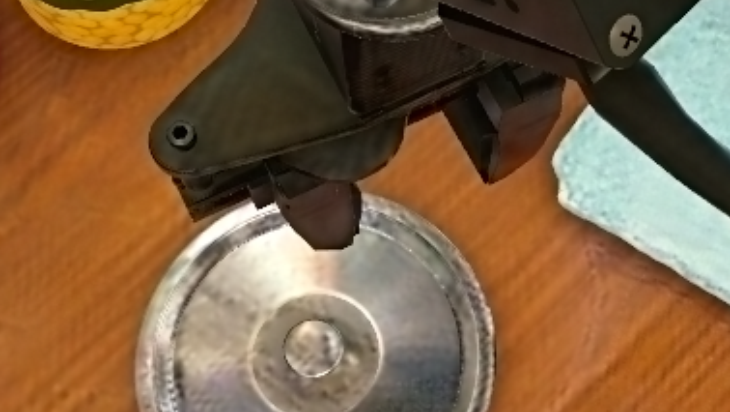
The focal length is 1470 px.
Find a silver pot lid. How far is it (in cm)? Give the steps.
Pixel: (319, 345)
Edge pixels: (135, 384), (495, 353)
Size in pixels = sqrt((495 - 135)^2 + (384 - 353)^2) = 361 px
Real size ≈ 9.9 cm
Depth = focal length * real size / size in pixels = 1470 * 9.9 / 361 = 40.3 cm
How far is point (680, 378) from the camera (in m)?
0.409
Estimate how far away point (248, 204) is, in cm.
42.2
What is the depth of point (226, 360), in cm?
40.6
